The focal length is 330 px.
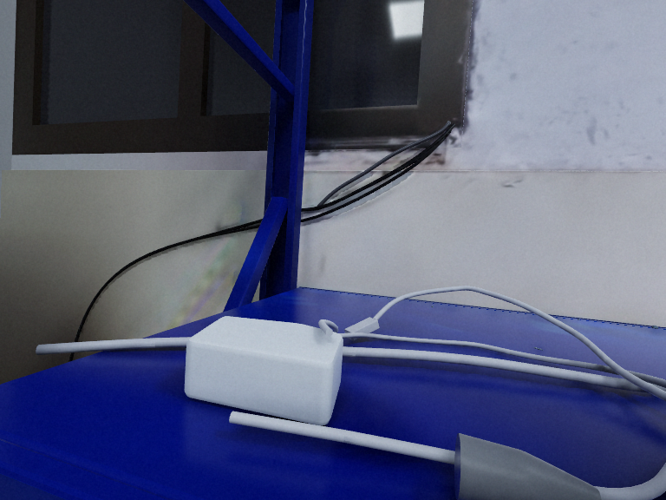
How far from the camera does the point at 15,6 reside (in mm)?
713

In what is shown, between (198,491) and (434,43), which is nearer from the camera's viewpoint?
(198,491)

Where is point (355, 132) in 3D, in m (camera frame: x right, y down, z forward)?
(0.035, -0.180, 0.502)

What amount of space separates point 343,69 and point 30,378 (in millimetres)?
528

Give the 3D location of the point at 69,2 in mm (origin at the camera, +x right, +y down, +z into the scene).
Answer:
(-552, -519, 689)

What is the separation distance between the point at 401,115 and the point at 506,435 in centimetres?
44.2

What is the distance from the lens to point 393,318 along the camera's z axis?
1.117ft

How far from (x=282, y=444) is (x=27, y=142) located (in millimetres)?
922

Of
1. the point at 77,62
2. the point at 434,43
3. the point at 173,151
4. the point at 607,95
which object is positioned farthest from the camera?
the point at 77,62

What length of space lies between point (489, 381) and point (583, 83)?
42.7 centimetres

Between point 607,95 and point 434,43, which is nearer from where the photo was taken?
point 607,95

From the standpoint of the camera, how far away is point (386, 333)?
28.1 centimetres

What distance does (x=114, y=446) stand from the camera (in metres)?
0.116

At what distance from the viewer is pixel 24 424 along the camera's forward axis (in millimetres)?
126

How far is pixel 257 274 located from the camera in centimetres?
41.8

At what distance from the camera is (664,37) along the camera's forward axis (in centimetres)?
39.2

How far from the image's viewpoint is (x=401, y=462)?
11.8 centimetres
